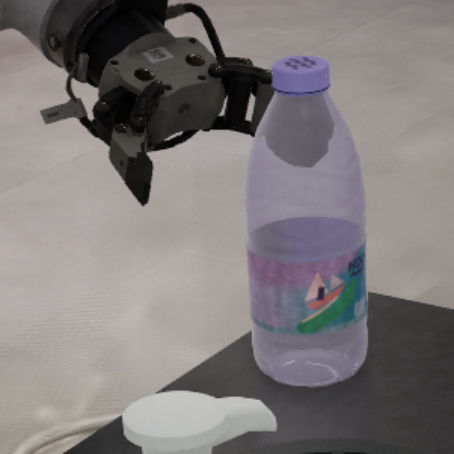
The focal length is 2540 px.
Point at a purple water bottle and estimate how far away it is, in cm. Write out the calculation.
Location: (293, 163)
Opposite edges: (302, 92), (310, 387)
Span in the image = √((310 - 302)² + (387 - 92)²) = 295 px
Real span ≈ 17.9 cm
Distance = focal length · real span / span in the image = 2540 · 17.9 / 295 = 154.1 cm
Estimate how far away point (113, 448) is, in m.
1.473
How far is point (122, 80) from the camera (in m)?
1.589
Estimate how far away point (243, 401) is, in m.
0.817
